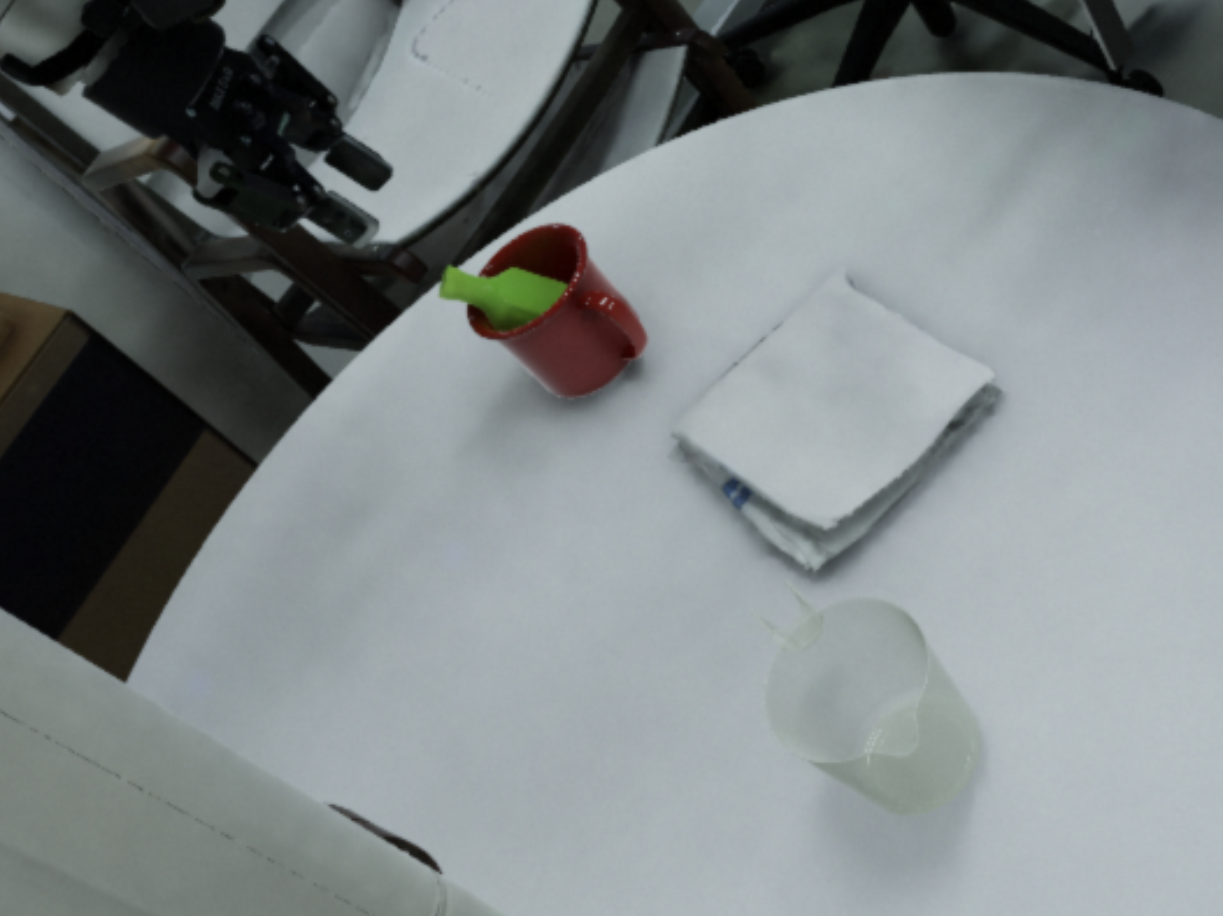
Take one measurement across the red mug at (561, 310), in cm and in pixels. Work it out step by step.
Physical size ≈ 7.9 cm
Edges: (512, 355), (603, 272)
Size in the image = √((603 - 512)² + (355 - 272)²) = 123 px
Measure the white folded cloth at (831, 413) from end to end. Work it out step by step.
Physical size ≈ 14.6 cm
Edges: (742, 513), (912, 323)
Size in the image = √((912 - 742)² + (513 - 323)²) = 255 px
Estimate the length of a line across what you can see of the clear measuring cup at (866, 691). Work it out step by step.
Physical size ≈ 8.1 cm
Edges: (781, 744), (932, 651)
Size in the image = √((932 - 781)² + (744 - 651)²) = 177 px
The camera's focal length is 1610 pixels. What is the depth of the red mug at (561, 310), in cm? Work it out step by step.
Depth = focal length · physical size / size in the image = 1610 · 7.9 / 123 = 103.4 cm
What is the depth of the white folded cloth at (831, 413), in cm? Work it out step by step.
Depth = focal length · physical size / size in the image = 1610 · 14.6 / 255 = 92.2 cm
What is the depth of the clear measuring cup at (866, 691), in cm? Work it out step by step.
Depth = focal length · physical size / size in the image = 1610 · 8.1 / 177 = 73.7 cm
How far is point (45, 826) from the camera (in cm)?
34.5
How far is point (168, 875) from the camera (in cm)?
36.9
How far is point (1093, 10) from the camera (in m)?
0.948
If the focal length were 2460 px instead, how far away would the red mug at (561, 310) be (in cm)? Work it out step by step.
Depth = focal length · physical size / size in the image = 2460 · 7.9 / 123 = 158.0 cm
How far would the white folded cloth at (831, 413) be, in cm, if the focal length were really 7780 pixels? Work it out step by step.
Depth = focal length · physical size / size in the image = 7780 · 14.6 / 255 = 445.4 cm
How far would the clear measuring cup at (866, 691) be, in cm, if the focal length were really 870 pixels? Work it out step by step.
Depth = focal length · physical size / size in the image = 870 · 8.1 / 177 = 39.8 cm
